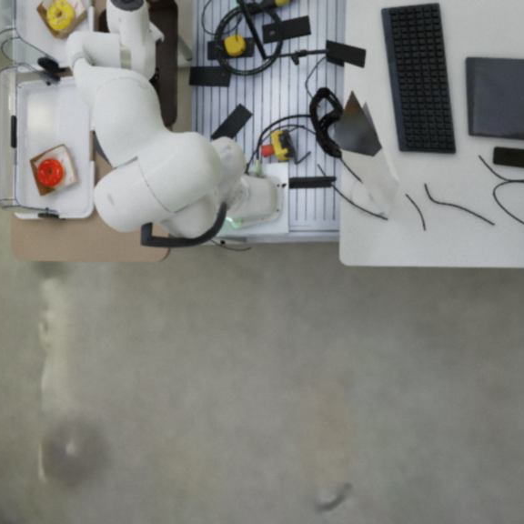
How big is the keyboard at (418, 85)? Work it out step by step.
True span ≈ 42.5 cm
Endpoints: (409, 5), (426, 152)
Span in pixels = sqrt((426 - 409)^2 + (152 - 5)^2) = 148 px
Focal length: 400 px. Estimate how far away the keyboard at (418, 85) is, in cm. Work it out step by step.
Depth = focal length * true span / span in pixels = 400 * 42.5 / 148 = 114.9 cm
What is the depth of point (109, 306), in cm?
232.3
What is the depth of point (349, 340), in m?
2.001
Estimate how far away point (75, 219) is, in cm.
133.7
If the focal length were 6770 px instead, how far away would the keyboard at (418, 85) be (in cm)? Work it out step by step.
Depth = focal length * true span / span in pixels = 6770 * 42.5 / 148 = 1944.1 cm
